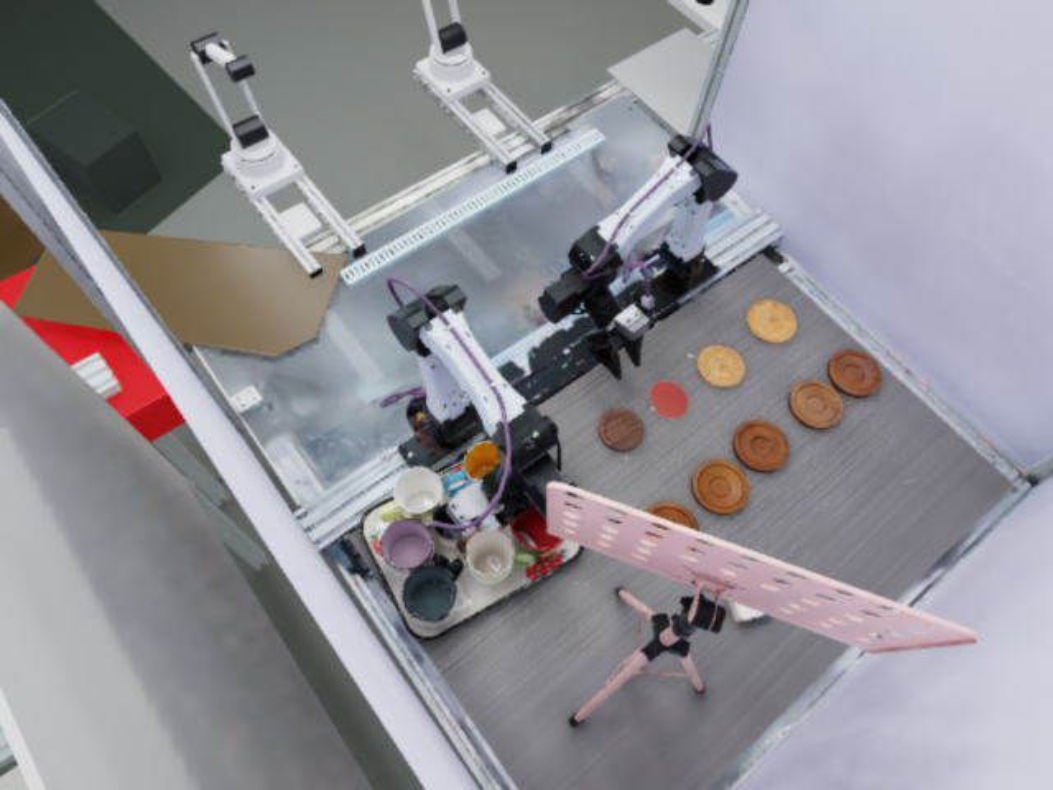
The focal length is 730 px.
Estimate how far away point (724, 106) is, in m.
1.65
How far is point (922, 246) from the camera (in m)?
1.43
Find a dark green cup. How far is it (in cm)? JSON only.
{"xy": [440, 591], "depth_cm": 128.7}
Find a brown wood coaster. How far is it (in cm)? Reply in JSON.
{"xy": [854, 377], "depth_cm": 153.2}
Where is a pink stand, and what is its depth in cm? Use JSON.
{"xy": [581, 522], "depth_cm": 79.7}
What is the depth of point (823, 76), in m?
1.40
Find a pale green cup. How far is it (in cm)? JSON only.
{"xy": [426, 487], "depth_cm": 134.7}
